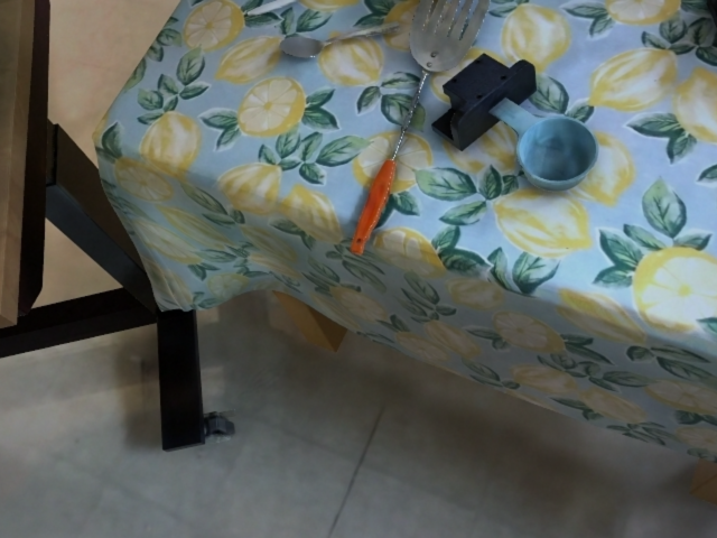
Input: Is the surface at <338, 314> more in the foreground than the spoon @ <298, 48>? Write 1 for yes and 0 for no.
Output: 0
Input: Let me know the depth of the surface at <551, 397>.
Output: It's about 853 mm away.
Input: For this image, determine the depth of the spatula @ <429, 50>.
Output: Estimated at 753 mm.
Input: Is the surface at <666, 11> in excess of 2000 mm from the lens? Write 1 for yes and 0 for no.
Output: 0
